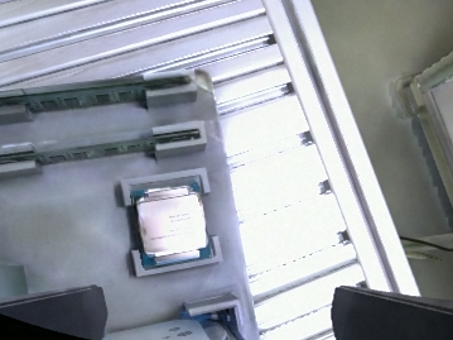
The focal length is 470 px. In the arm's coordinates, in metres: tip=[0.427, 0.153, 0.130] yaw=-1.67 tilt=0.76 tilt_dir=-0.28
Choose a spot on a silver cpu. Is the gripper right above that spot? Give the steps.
Silver cpu: at (182, 220)
Going straight down, the gripper lands at: (178, 276)
Offset right in the image ≈ 0.001 m
Offset up in the image ≈ 0.037 m
Image right, in the arm's axes = (cos(yaw), sin(yaw)) = (cos(-1.67), sin(-1.67)) = (-0.099, -0.995)
Image up, in the arm's axes = (-sin(yaw), cos(yaw)) = (0.995, -0.099)
Move = offset right × image right + offset up × image up = 0.001 × (-0.099, -0.995) + 0.037 × (0.995, -0.099) = (0.037, -0.005) m
Target = tip + move = (0.427, 0.153) + (0.037, -0.005) = (0.464, 0.148) m
Length of the move = √(0.037² + (-0.005)²) = 0.037 m
Lined up (within 0.02 m)? 0.037 ≥ 0.02, so no
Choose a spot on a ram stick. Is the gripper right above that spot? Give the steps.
Ram stick: at (86, 99)
Going straight down, the gripper lands at: (178, 276)
Offset right in the image ≈ -0.062 m
Offset up in the image ≈ 0.116 m
Image right, in the arm's axes = (cos(yaw), sin(yaw)) = (cos(-1.67), sin(-1.67)) = (-0.099, -0.995)
Image up, in the arm's axes = (-sin(yaw), cos(yaw)) = (0.995, -0.099)
Move = offset right × image right + offset up × image up = -0.062 × (-0.099, -0.995) + 0.116 × (0.995, -0.099) = (0.122, 0.050) m
Target = tip + move = (0.427, 0.153) + (0.122, 0.050) = (0.549, 0.203) m
Length of the move = √(0.122² + 0.050²) = 0.132 m
Lined up (within 0.02 m)? 0.132 ≥ 0.02, so no
